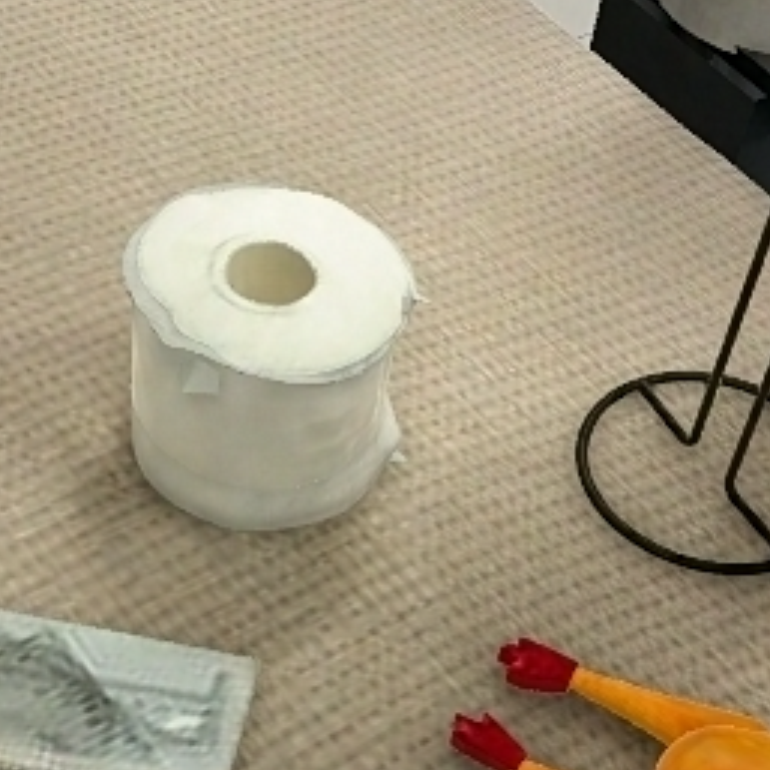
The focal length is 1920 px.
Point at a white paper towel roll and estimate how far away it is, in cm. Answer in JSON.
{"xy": [214, 268], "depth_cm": 84.7}
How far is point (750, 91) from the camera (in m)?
1.119
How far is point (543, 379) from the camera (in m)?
0.951
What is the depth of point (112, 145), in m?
1.059
